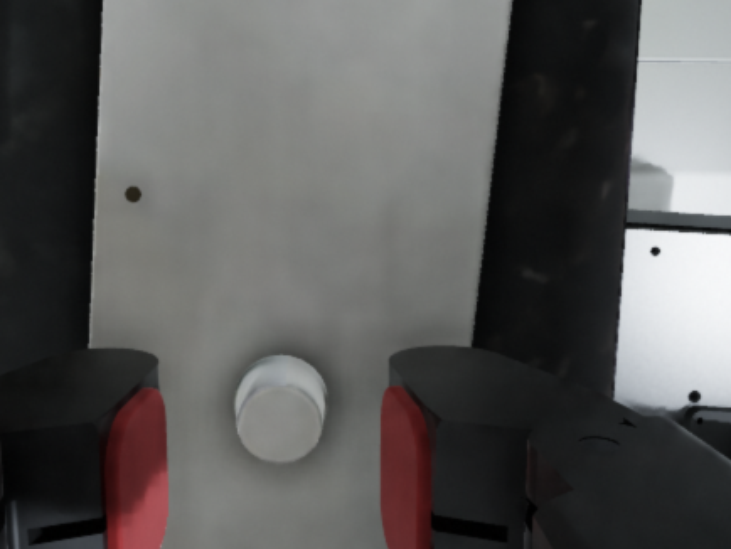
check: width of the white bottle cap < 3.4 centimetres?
Yes.
